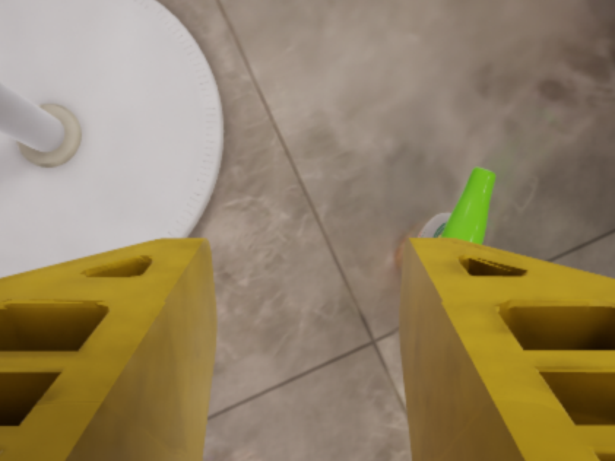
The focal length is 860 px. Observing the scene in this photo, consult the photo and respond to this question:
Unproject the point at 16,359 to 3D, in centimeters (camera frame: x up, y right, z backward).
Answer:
(-0.9, -2.0, -5.9)

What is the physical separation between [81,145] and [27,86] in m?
0.084

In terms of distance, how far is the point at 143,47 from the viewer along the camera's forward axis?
890 millimetres

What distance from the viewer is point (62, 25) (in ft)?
2.932

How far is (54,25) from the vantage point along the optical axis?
89.4 cm

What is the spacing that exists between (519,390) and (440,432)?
1.9 cm

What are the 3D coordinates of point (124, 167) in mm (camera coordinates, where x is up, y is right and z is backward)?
(64, -184, -874)

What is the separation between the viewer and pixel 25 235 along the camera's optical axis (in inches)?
34.34

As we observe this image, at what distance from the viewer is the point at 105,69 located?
0.885 meters

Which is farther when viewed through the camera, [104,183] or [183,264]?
[104,183]

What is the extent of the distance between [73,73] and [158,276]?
855 millimetres

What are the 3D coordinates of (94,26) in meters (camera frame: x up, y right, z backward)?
(0.211, -0.220, -0.893)

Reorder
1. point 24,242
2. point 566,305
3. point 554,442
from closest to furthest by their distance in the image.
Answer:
point 554,442
point 566,305
point 24,242

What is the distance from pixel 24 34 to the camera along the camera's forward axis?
0.894 m

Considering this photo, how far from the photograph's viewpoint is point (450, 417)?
67 mm

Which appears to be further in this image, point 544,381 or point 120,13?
point 120,13

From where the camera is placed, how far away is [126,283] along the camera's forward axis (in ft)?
0.244

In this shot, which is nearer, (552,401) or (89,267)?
(552,401)

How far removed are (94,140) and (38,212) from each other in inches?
3.58

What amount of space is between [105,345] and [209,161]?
825 millimetres

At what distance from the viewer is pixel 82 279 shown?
76 millimetres

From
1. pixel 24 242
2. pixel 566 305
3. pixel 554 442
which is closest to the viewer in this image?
pixel 554 442
